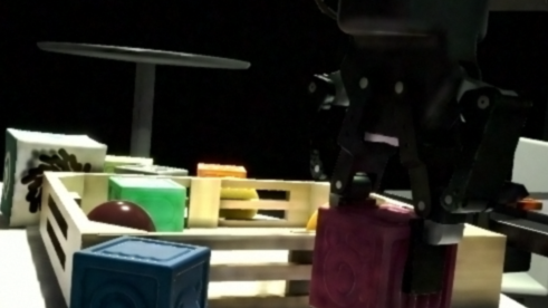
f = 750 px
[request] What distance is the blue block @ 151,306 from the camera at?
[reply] Roughly 36.9 cm
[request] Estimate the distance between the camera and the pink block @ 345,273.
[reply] Roughly 36.8 cm
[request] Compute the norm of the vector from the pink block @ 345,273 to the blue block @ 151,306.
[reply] Roughly 9.6 cm
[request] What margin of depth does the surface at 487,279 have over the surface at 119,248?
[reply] Roughly 13.5 cm
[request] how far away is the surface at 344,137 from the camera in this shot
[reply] Roughly 39.0 cm
